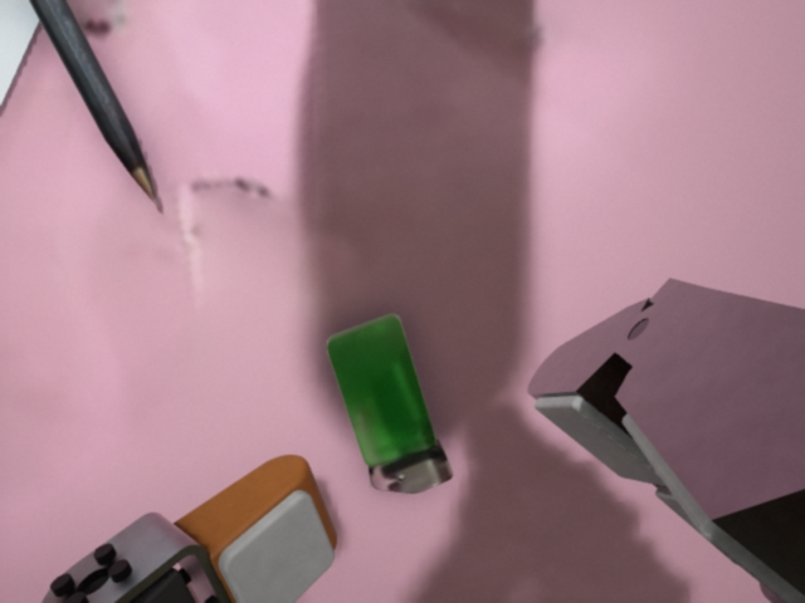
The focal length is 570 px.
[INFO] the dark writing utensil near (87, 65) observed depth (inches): 7
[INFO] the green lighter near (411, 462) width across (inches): 1
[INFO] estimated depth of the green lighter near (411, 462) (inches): 9
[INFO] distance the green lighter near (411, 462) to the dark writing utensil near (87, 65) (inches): 7
